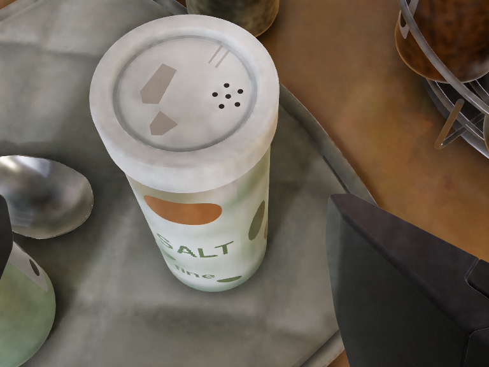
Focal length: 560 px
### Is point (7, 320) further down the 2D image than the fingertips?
Yes.

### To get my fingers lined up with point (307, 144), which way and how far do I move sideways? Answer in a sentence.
I'd say 3.9 centimeters right.

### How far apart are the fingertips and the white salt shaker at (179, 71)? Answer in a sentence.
The fingertips are 4.0 centimeters from the white salt shaker at (179, 71).

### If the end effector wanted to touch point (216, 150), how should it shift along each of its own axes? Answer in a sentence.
Travel 0.8 centimeters right, 0.8 centimeters up and 1.7 centimeters forward.

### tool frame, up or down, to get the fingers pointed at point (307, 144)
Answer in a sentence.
In the tool frame, pointing straight at point (307, 144) requires the gripper to move down.

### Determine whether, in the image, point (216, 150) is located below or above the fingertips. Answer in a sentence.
Point (216, 150) appears above the fingertips in the image.

